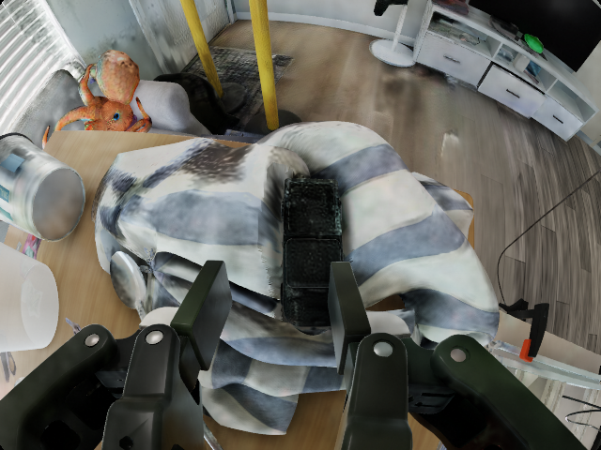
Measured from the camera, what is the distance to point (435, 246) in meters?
0.097

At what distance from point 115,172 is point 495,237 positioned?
1.550m

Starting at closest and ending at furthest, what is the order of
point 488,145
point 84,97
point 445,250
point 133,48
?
point 445,250 < point 84,97 < point 133,48 < point 488,145

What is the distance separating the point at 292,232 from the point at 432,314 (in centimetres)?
8.3

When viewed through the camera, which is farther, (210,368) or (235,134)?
(235,134)

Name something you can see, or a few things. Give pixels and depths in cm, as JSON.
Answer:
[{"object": "silver metal cylinder", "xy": [48, 187], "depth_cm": 13.0}]

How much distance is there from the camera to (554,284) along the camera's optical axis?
39.71 inches

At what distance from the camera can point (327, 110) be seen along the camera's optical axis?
1.399 metres

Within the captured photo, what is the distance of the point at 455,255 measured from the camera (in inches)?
3.68

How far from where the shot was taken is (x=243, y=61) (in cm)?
158.5

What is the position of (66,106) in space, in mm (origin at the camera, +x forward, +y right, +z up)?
(694, -1014, 514)

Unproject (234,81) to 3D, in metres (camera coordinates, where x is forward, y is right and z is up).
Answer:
(1.504, -0.446, 0.971)

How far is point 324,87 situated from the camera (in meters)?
1.471

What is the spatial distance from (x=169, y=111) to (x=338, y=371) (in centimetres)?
96.4

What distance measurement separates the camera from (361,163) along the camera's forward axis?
4.85 inches

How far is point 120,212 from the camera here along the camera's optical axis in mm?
125

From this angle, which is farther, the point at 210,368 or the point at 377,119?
the point at 377,119

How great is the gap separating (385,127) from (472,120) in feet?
2.403
